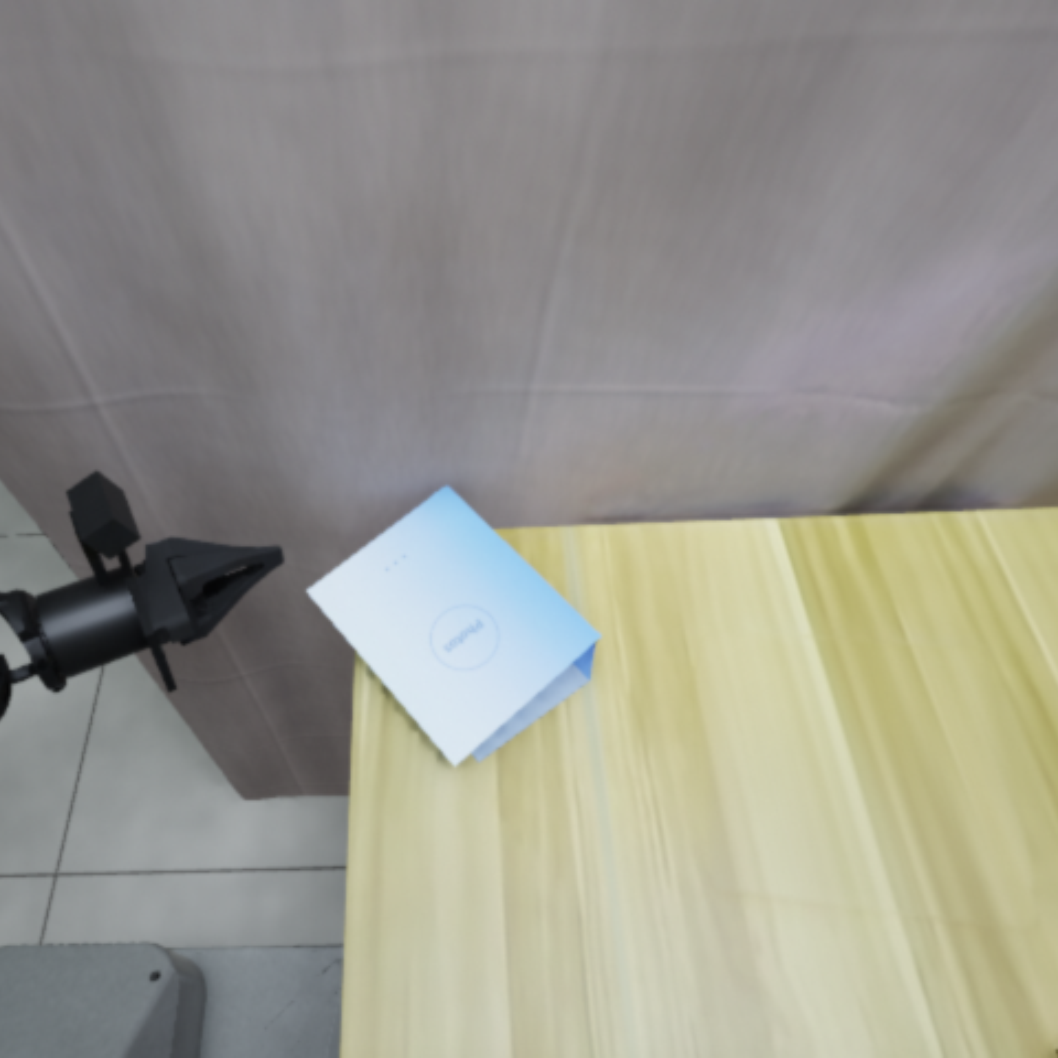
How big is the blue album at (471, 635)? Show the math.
True size ~ 15.9 cm
Edges: (383, 531), (540, 716)
Size in the image = sqrt((540 - 383)**2 + (716 - 531)**2) = 243 px
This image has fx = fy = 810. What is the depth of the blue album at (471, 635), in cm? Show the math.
Depth = focal length * true size / size in the image = 810 * 15.9 / 243 = 53.0 cm
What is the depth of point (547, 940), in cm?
43.7
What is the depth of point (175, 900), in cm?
114.3
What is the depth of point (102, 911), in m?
1.14
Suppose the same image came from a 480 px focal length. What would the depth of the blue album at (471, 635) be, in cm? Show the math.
Depth = focal length * true size / size in the image = 480 * 15.9 / 243 = 31.4 cm
